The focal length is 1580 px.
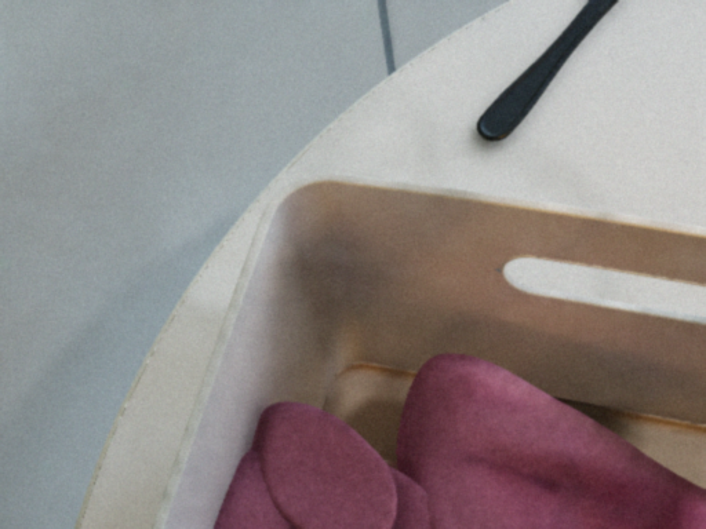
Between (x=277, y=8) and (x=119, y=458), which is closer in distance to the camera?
(x=119, y=458)

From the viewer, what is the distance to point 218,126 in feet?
4.092

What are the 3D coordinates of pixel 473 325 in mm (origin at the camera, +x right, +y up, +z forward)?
(56, -28, 730)

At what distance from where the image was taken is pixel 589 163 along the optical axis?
33.02 inches

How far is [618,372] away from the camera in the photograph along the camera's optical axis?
731 millimetres

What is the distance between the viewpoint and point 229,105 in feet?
4.088

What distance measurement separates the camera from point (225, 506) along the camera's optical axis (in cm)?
64.9

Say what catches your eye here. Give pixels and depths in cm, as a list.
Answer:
- black plastic table knife (508, 113): 85.5 cm

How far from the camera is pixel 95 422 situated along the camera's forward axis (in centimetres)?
131.8

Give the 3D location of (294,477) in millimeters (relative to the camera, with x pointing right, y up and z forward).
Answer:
(-24, -89, 656)

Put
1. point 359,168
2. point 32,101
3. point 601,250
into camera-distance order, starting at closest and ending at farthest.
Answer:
point 601,250
point 359,168
point 32,101

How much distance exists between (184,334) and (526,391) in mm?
207

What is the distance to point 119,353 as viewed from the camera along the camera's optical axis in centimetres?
129.4

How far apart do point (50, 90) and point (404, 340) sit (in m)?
0.387

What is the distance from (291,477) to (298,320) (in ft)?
0.281

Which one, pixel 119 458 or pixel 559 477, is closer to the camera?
pixel 559 477

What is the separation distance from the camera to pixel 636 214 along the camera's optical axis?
32.29 inches

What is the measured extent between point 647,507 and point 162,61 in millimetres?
591
